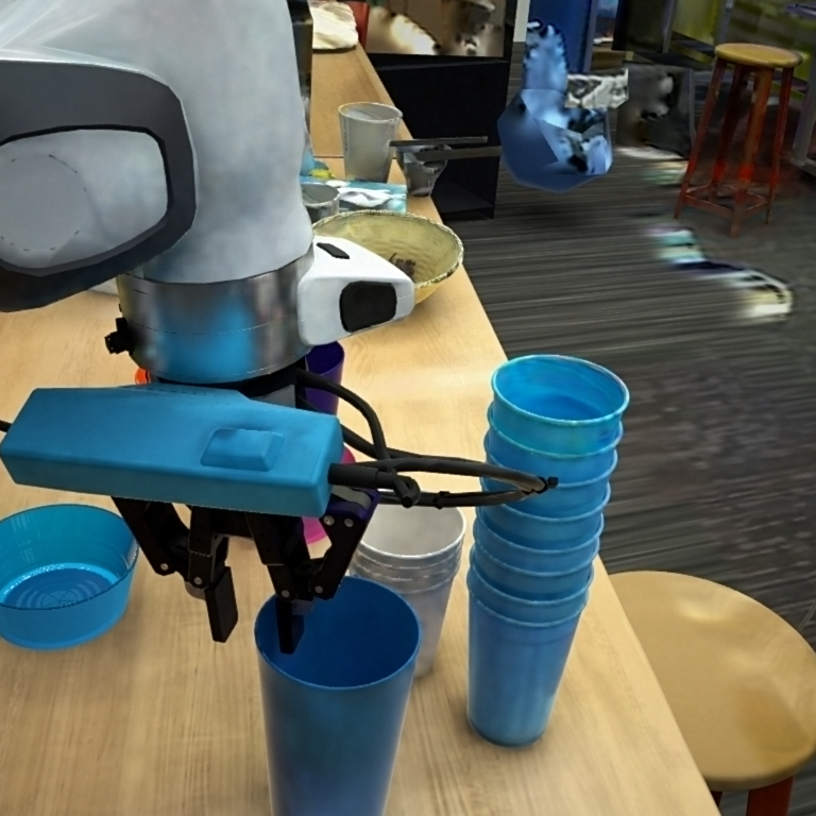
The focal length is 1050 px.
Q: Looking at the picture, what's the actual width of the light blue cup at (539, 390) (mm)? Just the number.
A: 70
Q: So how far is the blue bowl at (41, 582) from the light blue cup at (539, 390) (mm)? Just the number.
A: 415
